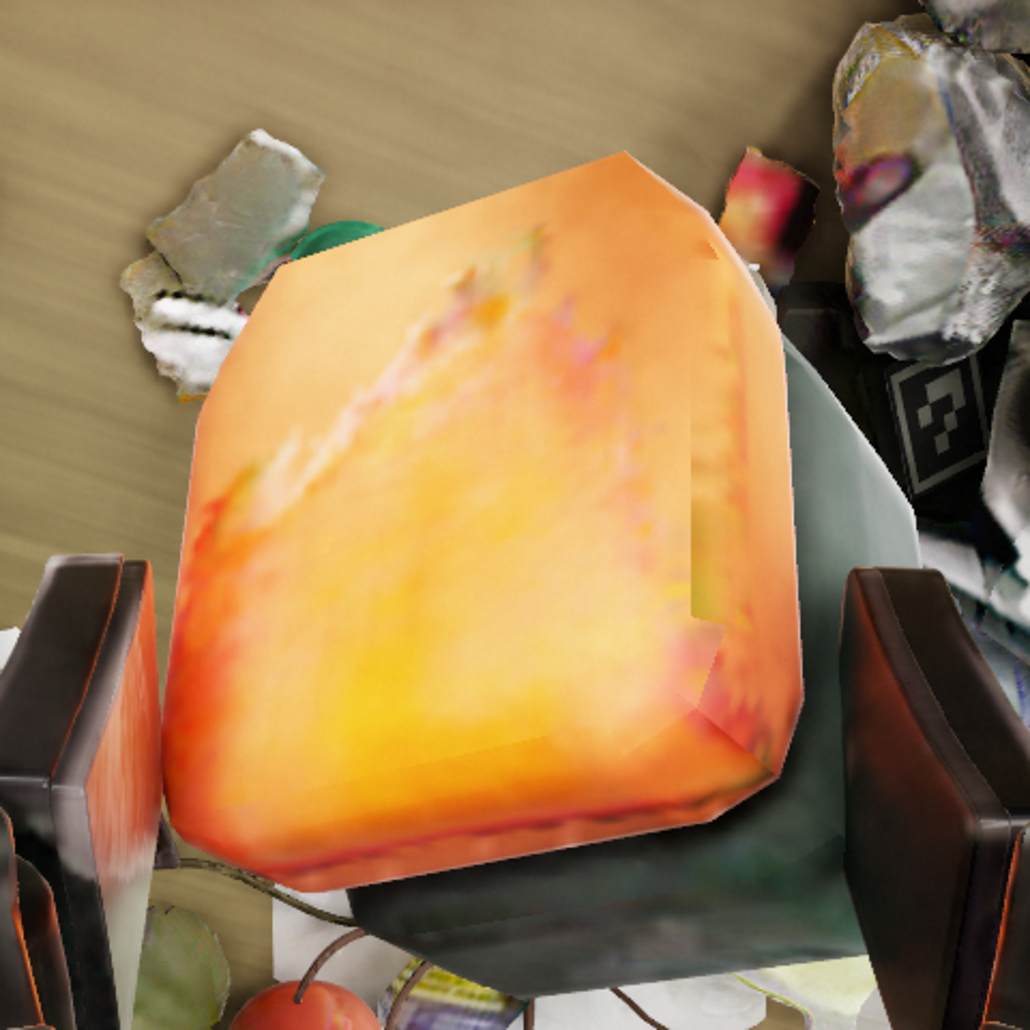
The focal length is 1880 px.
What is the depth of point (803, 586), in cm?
14.8
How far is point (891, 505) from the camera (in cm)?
16.4
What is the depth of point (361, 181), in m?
0.65
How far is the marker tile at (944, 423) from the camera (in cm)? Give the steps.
Physical size: about 3.5 cm
Edge pixels: (897, 433), (989, 414)
Apparent size = sqrt((989 - 897)^2 + (433 - 414)^2) = 94 px
Distance from the camera = focal length * physical size / apparent size = 1880 * 3.5 / 94 = 70.0 cm
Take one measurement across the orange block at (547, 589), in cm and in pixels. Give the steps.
Physical size: about 7.0 cm
Edge pixels: (499, 990), (599, 159)
Apparent size = sqrt((599 - 499)^2 + (990 - 159)^2) = 837 px
